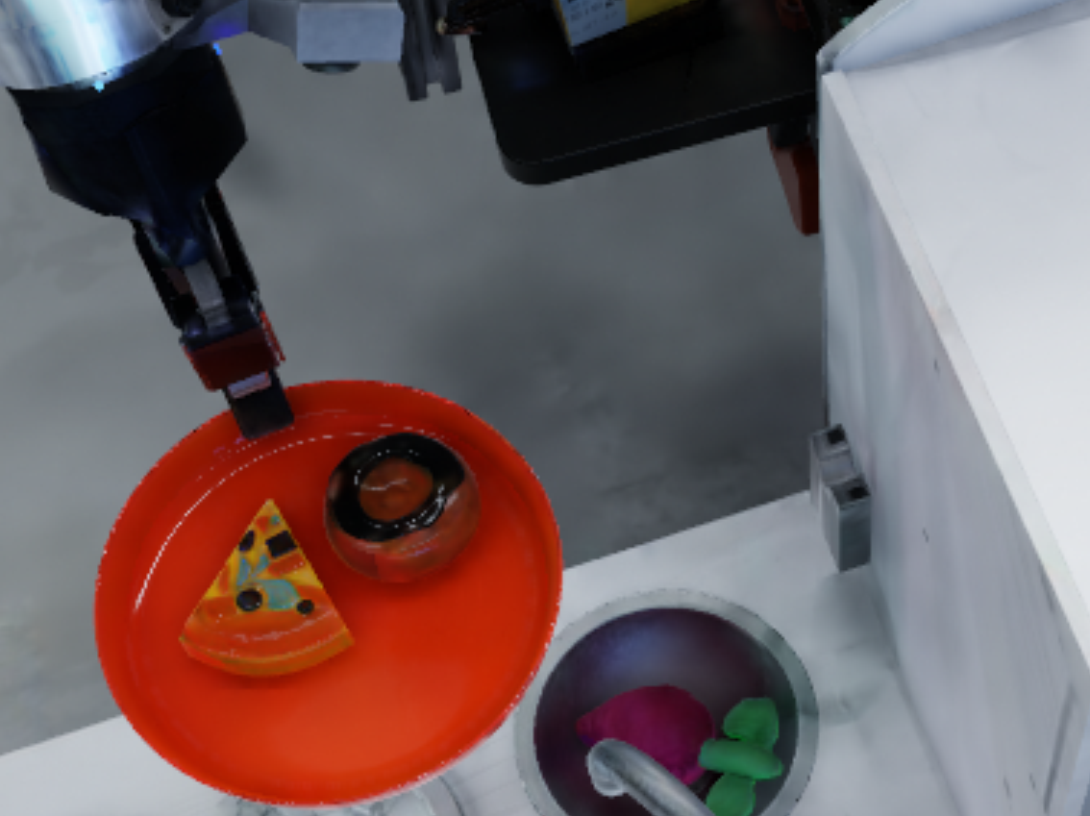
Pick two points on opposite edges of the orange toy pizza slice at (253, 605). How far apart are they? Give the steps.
True size ≈ 5.7 cm
Opposite edges: (185, 645), (313, 571)
Apparent size = √((313 - 185)² + (645 - 571)²) = 148 px
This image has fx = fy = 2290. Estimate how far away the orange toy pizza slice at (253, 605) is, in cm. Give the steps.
Distance from the camera = focal length · true size / apparent size = 2290 · 5.7 / 148 = 88.2 cm
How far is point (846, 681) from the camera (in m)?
1.232
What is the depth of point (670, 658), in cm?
127.7
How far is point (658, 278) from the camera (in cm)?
186.7
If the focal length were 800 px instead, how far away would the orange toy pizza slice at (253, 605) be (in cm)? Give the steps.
Distance from the camera = focal length · true size / apparent size = 800 · 5.7 / 148 = 30.8 cm
